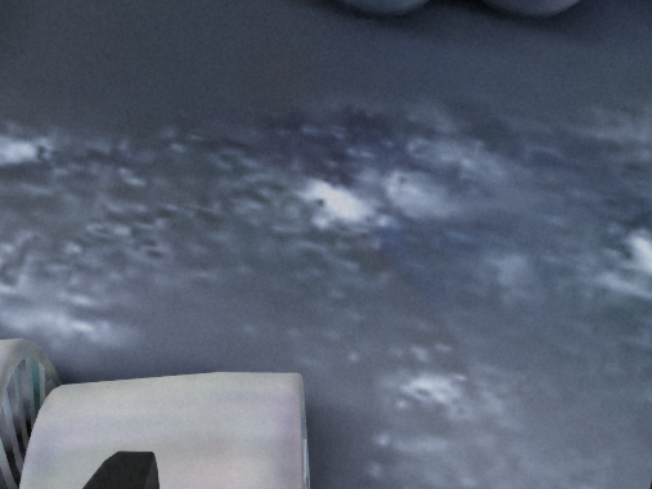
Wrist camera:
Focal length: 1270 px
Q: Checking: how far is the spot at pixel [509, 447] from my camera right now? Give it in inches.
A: approximately 7.9 inches
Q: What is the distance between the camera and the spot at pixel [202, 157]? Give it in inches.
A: approximately 8.3 inches
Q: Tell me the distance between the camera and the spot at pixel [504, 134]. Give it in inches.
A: approximately 8.3 inches
